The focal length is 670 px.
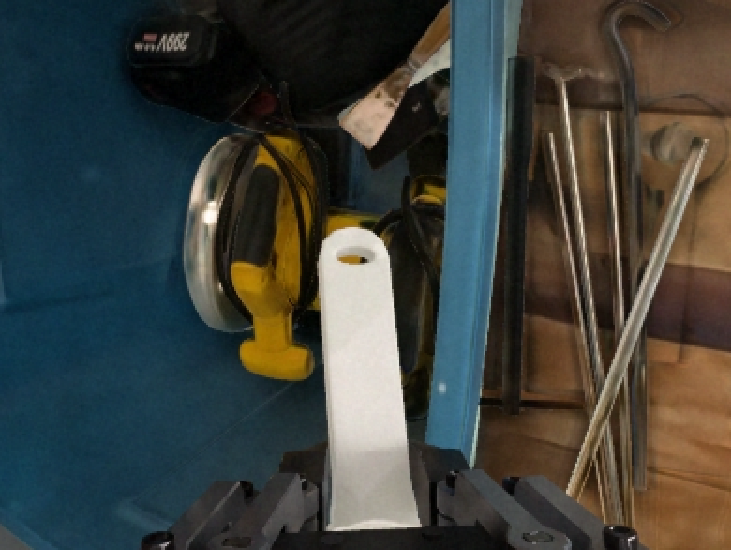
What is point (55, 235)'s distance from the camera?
0.67m

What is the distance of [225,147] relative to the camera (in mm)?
699

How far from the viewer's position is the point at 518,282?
440 millimetres

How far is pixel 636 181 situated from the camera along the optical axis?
0.41 metres

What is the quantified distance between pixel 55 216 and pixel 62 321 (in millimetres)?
115

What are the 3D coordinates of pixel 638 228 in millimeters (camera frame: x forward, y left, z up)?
(411, -166, 29)

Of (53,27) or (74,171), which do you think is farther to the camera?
(74,171)

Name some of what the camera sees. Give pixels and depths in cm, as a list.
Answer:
- steel rod (602,406): 43.4 cm
- white plastic scoop (364,451): 21.2 cm
- putty knife (366,124): 69.9 cm
- yellow circular saw (238,252): 61.0 cm
- dark hook rod (641,10): 38.8 cm

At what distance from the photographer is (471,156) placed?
12.72 inches

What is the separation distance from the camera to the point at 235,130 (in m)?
0.85

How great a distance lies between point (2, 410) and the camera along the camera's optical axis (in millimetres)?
656

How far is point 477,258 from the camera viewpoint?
1.093 feet

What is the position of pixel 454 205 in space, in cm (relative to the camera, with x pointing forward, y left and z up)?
(33.2, -4.4, 3.5)

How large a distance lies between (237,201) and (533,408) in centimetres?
39.7

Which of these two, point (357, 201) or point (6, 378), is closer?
point (6, 378)

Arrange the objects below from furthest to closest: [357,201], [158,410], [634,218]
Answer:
1. [357,201]
2. [158,410]
3. [634,218]

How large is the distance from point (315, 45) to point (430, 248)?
259 millimetres

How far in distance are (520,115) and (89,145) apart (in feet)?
1.54
